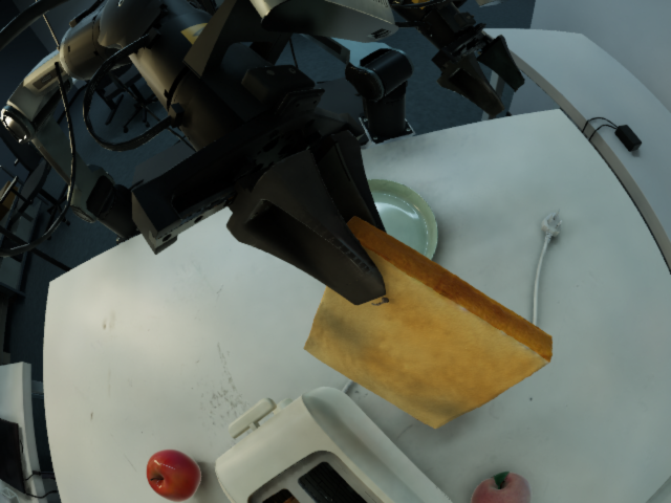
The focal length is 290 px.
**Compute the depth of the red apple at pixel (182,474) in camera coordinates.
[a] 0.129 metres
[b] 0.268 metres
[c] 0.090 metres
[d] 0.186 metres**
[b] 0.268 metres

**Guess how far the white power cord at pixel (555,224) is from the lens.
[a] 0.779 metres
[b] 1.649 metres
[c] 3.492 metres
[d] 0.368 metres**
[d] 0.368 metres

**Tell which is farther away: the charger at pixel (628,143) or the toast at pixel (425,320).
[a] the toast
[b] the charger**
[b] the charger

